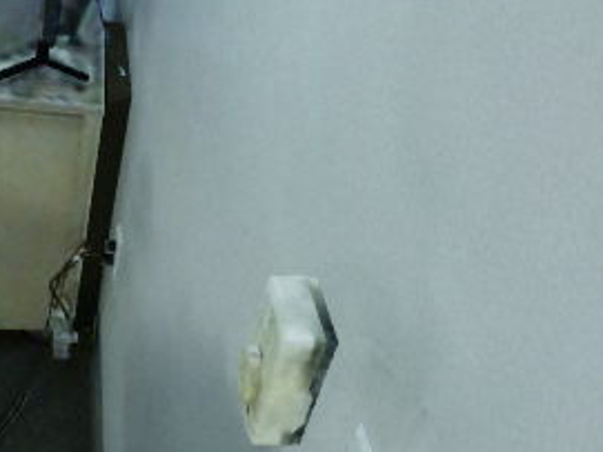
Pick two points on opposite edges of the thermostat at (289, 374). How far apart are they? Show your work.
Real span ≈ 13.0 cm
Edges: (283, 444), (300, 276)
Span in pixels = √((300 - 283)² + (444 - 276)²) = 169 px
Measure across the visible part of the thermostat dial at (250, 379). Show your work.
Real span ≈ 4.2 cm
Edges: (250, 345), (250, 403)
Span in pixels = 403 - 345 = 58 px
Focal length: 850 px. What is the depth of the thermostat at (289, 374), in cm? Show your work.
Distance from the camera = focal length × real span / span in pixels = 850 × 13.0 / 169 = 65.4 cm
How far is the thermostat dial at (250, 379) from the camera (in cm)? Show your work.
Distance from the camera = focal length × real span / span in pixels = 850 × 4.2 / 58 = 61.6 cm
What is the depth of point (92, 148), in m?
1.895
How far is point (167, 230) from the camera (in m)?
1.336
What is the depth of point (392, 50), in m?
0.572
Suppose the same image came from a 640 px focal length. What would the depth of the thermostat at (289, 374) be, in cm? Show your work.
Distance from the camera = focal length × real span / span in pixels = 640 × 13.0 / 169 = 49.2 cm
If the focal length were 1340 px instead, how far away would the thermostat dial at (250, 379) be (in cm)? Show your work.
Distance from the camera = focal length × real span / span in pixels = 1340 × 4.2 / 58 = 97.0 cm
